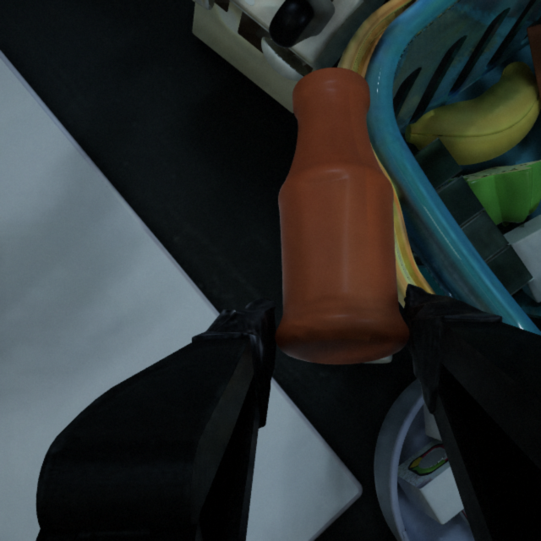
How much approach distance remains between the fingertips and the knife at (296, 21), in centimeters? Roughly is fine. That'd be 8 centimeters.
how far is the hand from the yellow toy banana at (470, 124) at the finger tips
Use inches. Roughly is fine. roughly 8 inches
